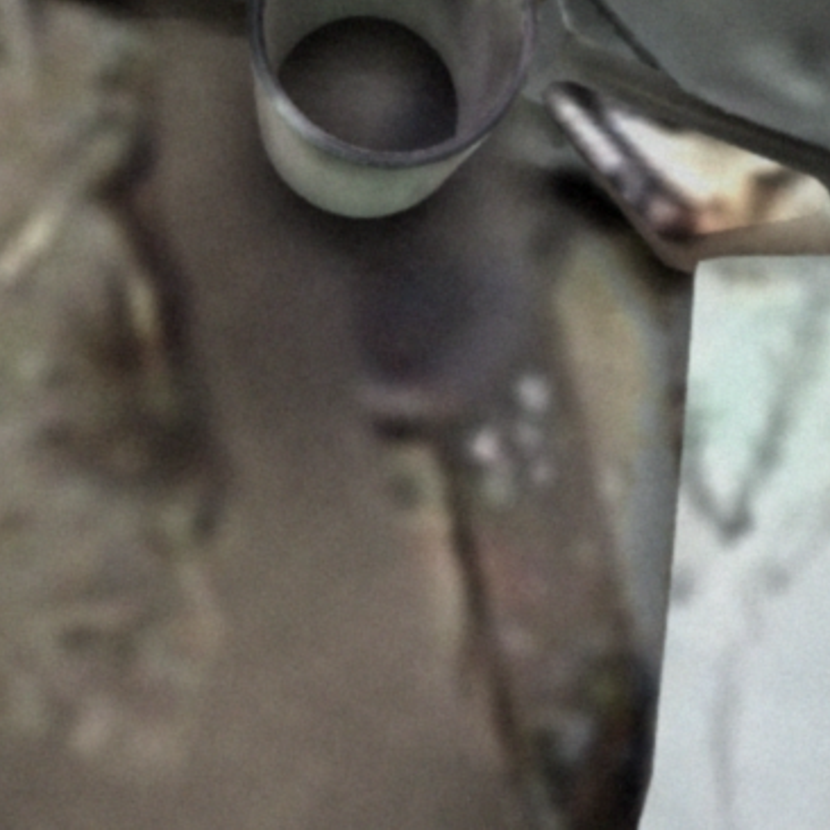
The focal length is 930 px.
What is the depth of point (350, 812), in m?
0.16
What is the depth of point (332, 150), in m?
0.11
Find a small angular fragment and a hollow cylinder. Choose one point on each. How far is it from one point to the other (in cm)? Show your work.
Small angular fragment: pixel (706, 221), depth ≈ 12.6 cm
Hollow cylinder: pixel (475, 26), depth ≈ 13.6 cm
Gap in the image plane ≈ 4.2 cm
Depth gap = 13.6 − 12.6 = 1.0 cm
Straight-line distance = √(gap in the image plane² + depth gap²) = √(4.2² + 1.0²) = 4.3 cm
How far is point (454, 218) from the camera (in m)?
0.16
